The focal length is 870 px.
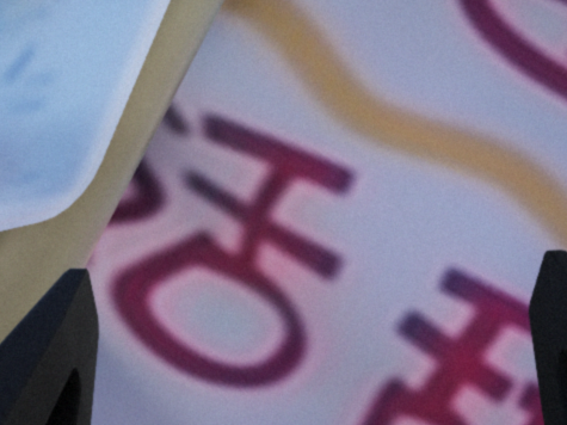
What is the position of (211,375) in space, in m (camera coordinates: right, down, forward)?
(-0.017, 0.039, 0.210)

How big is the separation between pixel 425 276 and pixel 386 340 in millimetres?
17

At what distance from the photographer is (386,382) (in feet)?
0.635

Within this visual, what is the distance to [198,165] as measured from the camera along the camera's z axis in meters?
0.213

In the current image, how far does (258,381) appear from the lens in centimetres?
20.6

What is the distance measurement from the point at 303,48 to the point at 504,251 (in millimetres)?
65

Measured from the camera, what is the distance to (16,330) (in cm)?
11.2

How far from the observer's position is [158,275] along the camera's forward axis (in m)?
0.219

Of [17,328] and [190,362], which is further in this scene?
[190,362]

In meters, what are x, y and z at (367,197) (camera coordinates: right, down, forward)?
(0.019, -0.003, 0.194)

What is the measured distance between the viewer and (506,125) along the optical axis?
19.5 cm

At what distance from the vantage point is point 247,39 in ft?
0.688

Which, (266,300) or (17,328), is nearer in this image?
(17,328)

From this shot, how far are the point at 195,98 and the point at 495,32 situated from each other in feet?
0.241

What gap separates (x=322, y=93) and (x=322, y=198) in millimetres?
24

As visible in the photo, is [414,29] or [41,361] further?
[414,29]

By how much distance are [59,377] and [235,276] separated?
96 millimetres

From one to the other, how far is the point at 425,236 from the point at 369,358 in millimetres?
30

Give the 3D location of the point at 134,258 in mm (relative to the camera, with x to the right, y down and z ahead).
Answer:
(-39, 12, 225)

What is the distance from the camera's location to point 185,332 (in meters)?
0.213

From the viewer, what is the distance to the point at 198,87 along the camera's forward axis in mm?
216
